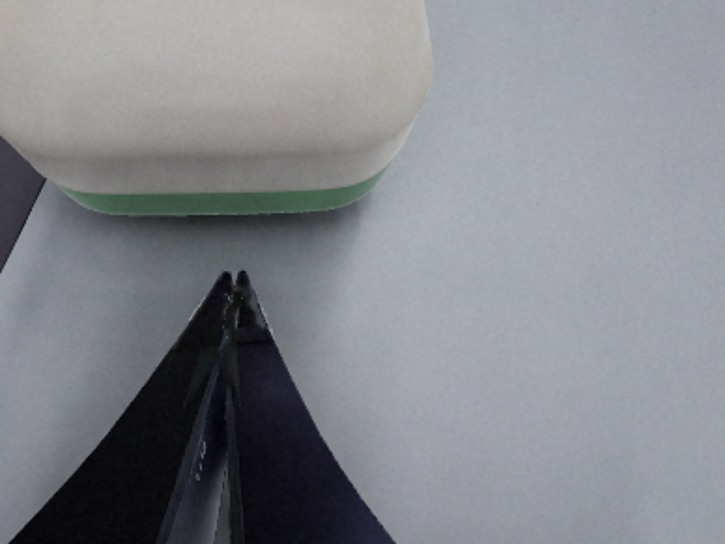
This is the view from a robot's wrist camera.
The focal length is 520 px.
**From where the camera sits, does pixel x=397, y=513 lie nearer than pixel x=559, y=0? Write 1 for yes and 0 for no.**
1

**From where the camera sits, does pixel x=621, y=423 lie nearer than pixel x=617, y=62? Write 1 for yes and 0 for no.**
1

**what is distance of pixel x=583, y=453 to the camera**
5.5 in

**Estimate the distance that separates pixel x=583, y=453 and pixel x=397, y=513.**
1.8 in

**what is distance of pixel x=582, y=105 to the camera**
6.2 in

